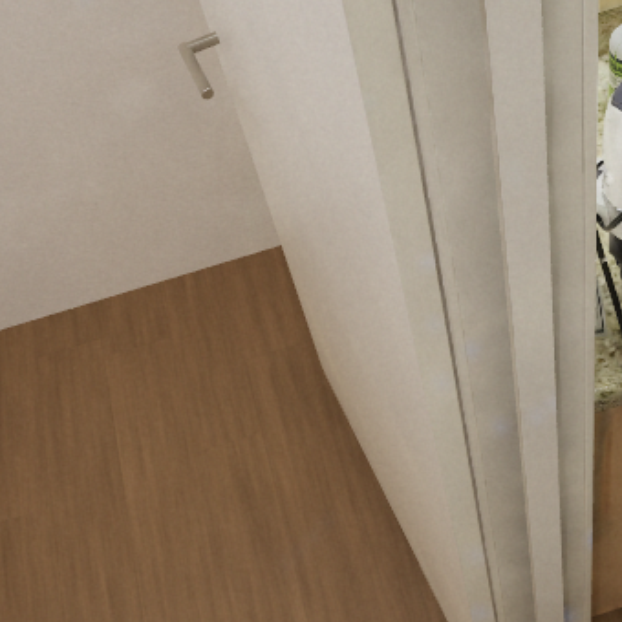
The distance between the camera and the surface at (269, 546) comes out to 220 centimetres.
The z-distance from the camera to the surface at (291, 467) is 230 centimetres.
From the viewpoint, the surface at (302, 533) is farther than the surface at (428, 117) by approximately 134 centimetres.
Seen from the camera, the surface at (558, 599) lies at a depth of 156 centimetres.
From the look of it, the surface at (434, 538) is 164 centimetres from the camera.
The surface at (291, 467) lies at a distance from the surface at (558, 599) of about 84 centimetres.
